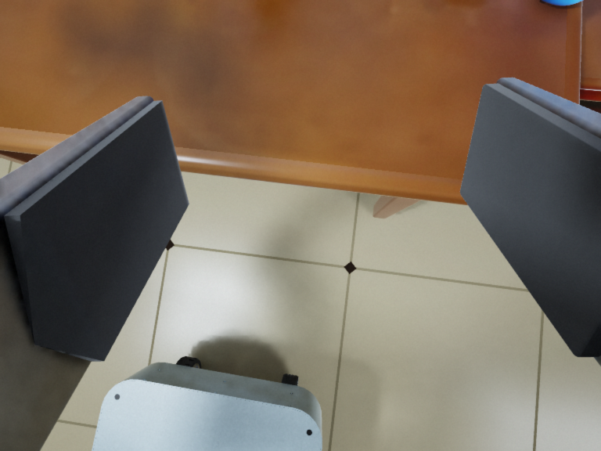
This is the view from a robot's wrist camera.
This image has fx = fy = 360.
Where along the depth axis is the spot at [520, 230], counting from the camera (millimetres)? 68 mm.
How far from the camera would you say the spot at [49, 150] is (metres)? 0.058 m.
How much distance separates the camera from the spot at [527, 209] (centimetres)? 6.6 cm.
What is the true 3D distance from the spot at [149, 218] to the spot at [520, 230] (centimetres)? 7.4 cm.
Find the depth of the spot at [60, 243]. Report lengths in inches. 2.0 in.
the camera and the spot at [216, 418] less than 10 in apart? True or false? False.
